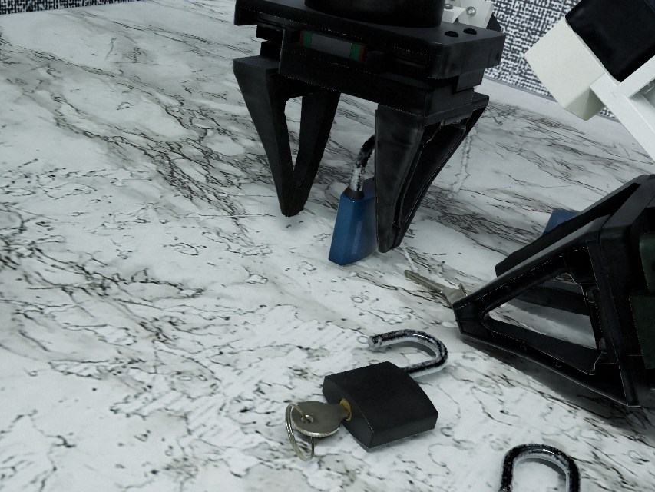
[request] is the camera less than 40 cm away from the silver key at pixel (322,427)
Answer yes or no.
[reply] yes
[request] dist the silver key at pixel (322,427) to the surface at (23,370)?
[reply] about 10.6 cm
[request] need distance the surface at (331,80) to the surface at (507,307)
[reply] about 13.7 cm
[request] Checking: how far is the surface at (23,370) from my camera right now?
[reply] about 27.5 cm
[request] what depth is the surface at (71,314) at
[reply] about 30.9 cm
